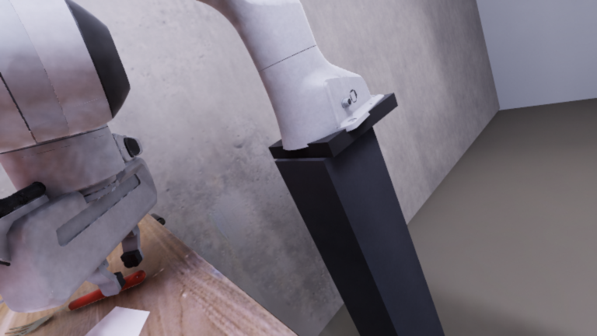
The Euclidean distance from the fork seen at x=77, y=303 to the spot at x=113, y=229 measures 5 inches.
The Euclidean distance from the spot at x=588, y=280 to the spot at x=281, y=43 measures 50 inches.
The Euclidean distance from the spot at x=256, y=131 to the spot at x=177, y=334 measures 33 inches.
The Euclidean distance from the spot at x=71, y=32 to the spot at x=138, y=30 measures 30 inches.
